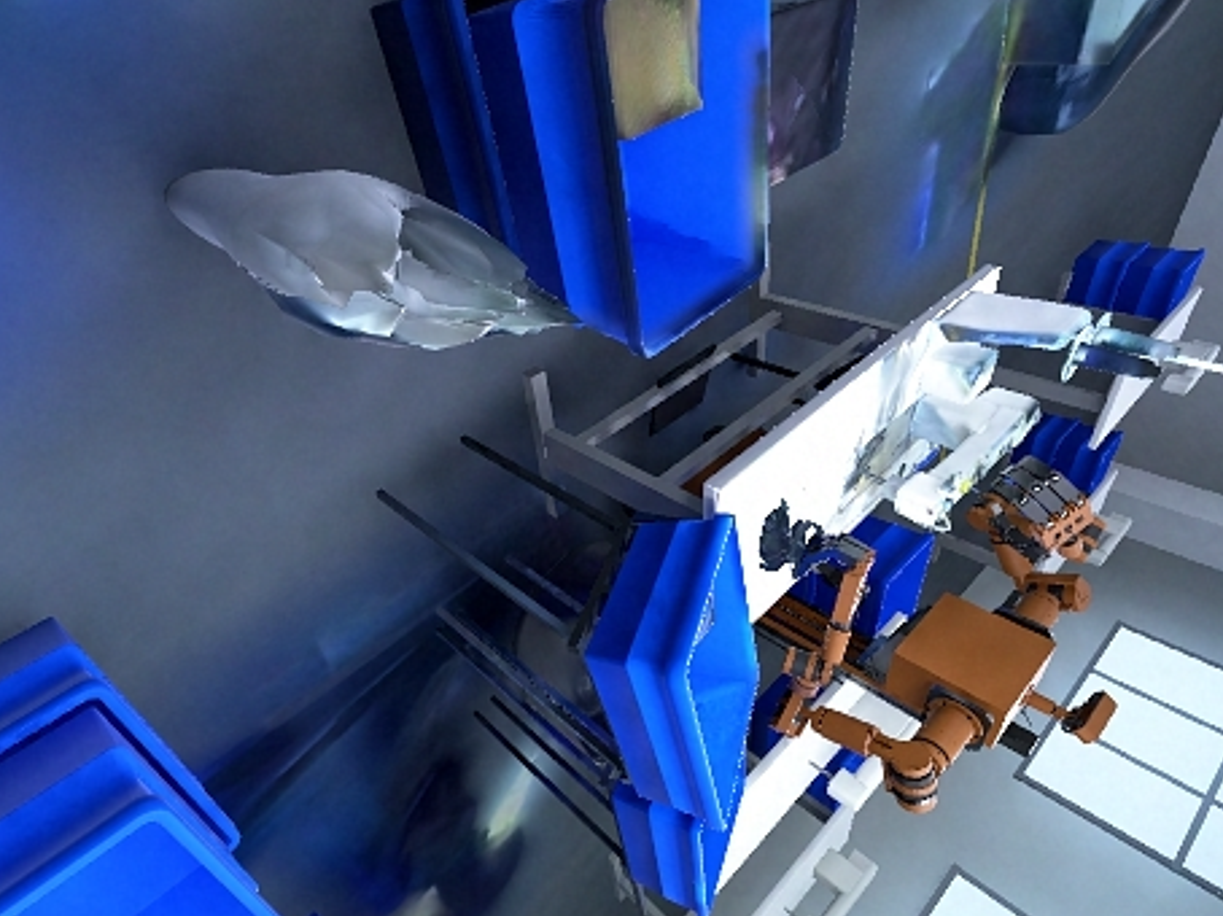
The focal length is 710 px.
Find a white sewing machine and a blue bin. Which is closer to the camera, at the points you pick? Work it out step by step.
White sewing machine: at (976, 448), depth ≈ 179.2 cm
Blue bin: at (655, 615), depth ≈ 126.4 cm
Depths: 126.4 < 179.2
Closer to the camera: blue bin
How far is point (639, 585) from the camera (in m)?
1.335
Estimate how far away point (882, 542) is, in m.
3.082
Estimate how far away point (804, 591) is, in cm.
329.3
